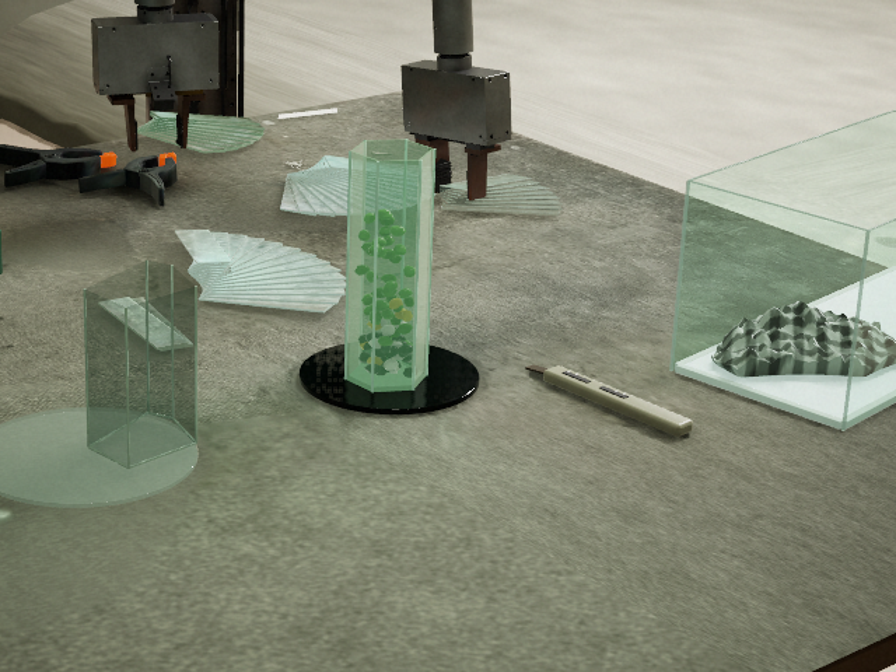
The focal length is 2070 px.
1. How long is the glass vase located at 398,205, measured along its longest visible side?
0.24 metres
2. From this vantage point, how far off is the green glass fan located at 515,196?
2.56 metres
3. Find the distance between the glass vase located at 398,205 and the camera.
1.92 metres
